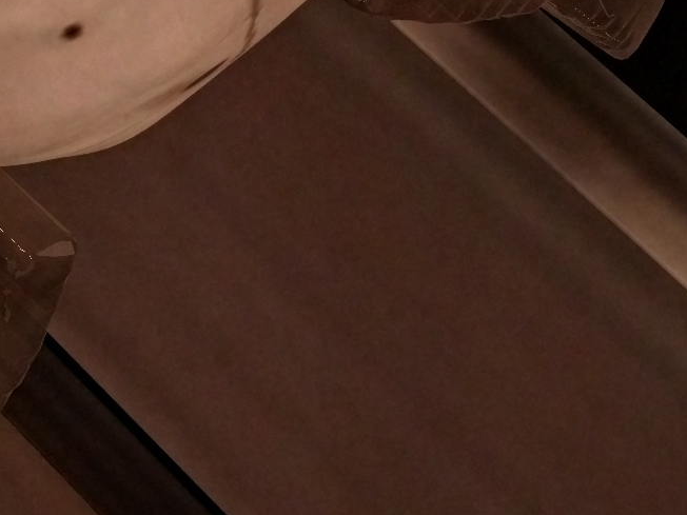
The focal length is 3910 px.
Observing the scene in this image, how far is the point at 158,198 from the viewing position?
0.612 meters

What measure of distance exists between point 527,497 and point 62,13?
18.3cm

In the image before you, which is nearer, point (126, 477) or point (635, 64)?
point (635, 64)

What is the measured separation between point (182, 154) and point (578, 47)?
0.090 meters

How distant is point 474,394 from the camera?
560 millimetres

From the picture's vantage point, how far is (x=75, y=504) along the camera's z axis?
2.607 feet

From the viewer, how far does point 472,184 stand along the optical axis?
0.533 m

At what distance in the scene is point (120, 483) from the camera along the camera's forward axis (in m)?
0.793

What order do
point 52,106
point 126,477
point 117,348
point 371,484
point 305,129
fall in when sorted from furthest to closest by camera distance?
point 126,477 → point 117,348 → point 371,484 → point 305,129 → point 52,106

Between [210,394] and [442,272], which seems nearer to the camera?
[442,272]

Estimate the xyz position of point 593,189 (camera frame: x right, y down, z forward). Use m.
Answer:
(0.033, -0.009, 0.513)

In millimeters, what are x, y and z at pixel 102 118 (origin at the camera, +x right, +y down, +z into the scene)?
(-26, -15, 417)

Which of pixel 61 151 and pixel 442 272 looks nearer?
pixel 61 151

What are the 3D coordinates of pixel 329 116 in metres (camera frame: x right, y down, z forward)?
(-0.002, -0.020, 0.556)

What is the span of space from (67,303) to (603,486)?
0.143 m

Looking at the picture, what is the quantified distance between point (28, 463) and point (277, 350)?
0.210m

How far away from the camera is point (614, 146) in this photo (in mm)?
518

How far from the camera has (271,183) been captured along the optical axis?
0.580m

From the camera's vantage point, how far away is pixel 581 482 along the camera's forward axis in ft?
1.797

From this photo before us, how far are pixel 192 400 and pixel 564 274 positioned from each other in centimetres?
12.6

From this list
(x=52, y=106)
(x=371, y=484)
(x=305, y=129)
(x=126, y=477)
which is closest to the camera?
(x=52, y=106)

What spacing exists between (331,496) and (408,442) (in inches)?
1.29

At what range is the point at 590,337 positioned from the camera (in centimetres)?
52.7
